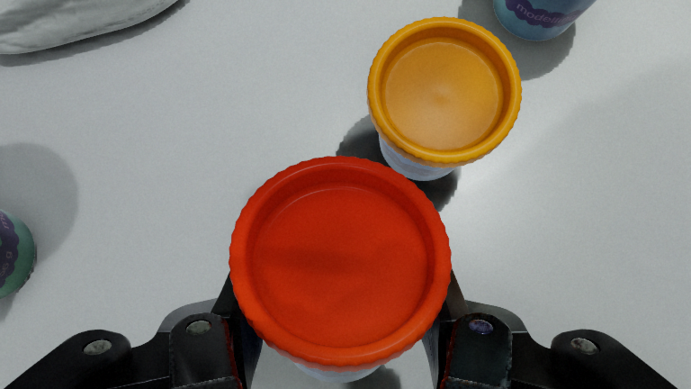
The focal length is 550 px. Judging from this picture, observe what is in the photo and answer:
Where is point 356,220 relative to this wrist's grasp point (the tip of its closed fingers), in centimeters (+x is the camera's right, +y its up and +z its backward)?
(0.4, 1.7, 2.4)

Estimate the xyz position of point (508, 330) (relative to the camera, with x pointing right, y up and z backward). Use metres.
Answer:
(0.033, -0.028, -0.112)

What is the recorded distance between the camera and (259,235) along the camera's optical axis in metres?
0.134

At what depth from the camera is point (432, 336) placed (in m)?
0.132

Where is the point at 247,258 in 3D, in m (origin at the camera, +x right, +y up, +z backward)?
(-0.022, -0.015, -0.126)

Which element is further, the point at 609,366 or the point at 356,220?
the point at 356,220

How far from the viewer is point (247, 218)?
0.129 meters

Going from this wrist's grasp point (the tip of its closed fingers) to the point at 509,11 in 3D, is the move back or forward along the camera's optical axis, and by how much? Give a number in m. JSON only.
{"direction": "forward", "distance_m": 0.069}

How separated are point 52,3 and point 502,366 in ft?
0.726

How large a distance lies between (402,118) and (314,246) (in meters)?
0.068

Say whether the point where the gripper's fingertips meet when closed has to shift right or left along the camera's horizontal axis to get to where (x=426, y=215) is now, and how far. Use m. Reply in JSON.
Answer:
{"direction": "right", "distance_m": 0.020}

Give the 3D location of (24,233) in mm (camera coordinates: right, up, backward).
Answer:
(-127, -15, -217)

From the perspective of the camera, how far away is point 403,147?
17.4 centimetres

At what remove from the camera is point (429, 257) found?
0.129 meters

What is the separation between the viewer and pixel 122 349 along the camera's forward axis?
10.6 cm

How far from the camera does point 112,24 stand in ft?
0.759

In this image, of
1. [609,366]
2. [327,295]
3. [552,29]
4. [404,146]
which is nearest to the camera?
[609,366]

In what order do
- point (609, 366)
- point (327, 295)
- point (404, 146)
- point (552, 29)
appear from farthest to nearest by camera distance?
1. point (552, 29)
2. point (404, 146)
3. point (327, 295)
4. point (609, 366)

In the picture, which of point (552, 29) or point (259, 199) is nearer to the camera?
point (259, 199)

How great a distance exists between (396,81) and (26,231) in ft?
0.517

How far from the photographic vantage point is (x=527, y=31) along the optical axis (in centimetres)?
23.4

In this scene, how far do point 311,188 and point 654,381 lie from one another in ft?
0.276

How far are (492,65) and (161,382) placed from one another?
0.142 metres

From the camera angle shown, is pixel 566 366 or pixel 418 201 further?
pixel 418 201

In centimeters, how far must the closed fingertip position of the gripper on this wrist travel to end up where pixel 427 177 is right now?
7.4

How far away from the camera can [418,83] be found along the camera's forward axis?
185 millimetres
